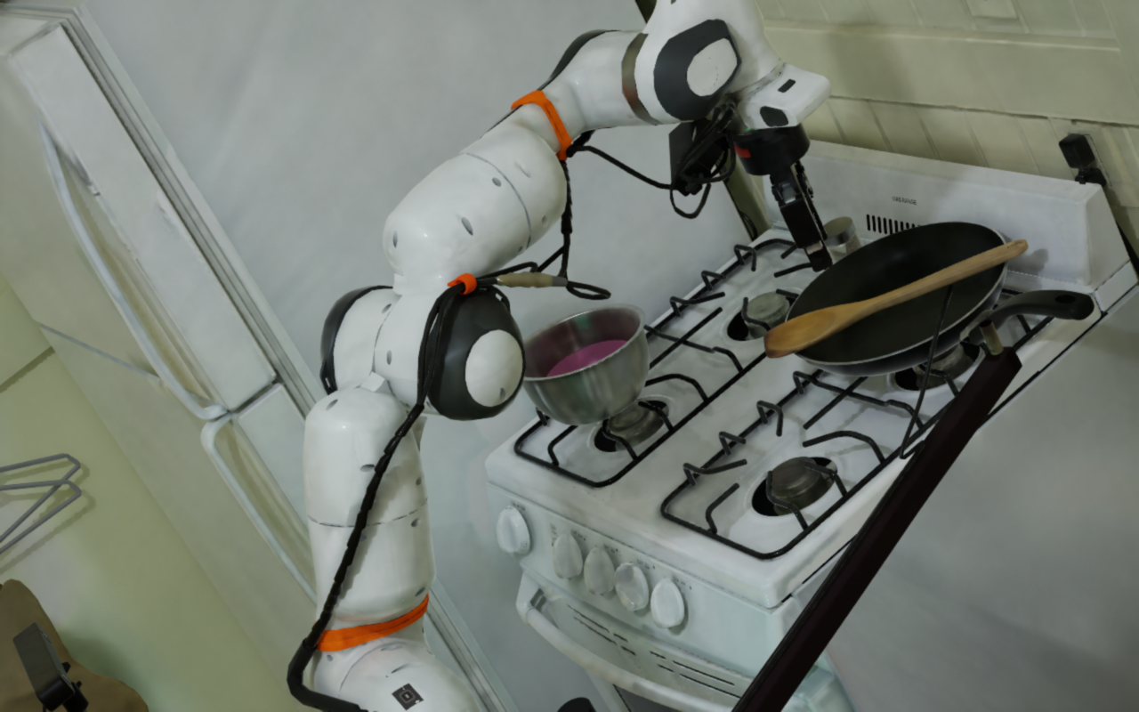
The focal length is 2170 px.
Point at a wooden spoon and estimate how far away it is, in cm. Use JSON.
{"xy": [813, 323], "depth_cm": 243.3}
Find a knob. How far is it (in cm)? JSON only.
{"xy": [563, 556], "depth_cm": 253.4}
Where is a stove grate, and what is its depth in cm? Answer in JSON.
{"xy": [832, 388], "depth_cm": 242.1}
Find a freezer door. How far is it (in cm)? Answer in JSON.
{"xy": [65, 257], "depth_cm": 274.9}
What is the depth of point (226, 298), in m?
2.541
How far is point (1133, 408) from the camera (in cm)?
242.4
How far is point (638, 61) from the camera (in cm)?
211.3
